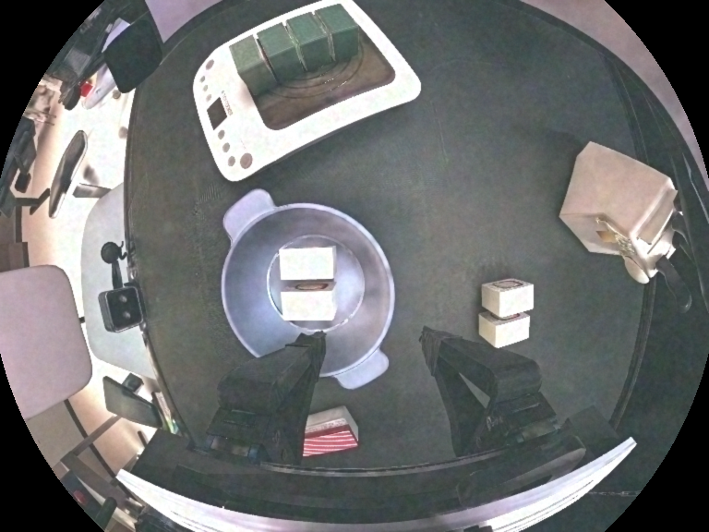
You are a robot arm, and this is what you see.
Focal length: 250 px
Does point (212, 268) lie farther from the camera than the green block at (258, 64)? yes
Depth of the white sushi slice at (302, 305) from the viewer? 17.1cm.
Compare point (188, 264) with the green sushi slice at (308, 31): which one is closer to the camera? The green sushi slice at (308, 31) is closest.
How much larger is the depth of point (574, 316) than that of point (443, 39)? It's 3.6cm farther away.
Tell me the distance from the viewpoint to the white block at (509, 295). 17.6cm from the camera.
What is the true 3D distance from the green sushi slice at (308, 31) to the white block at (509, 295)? That's roughly 25.1cm.
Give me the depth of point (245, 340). About 16.4cm.
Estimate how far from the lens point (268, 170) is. Close to 20.2cm.
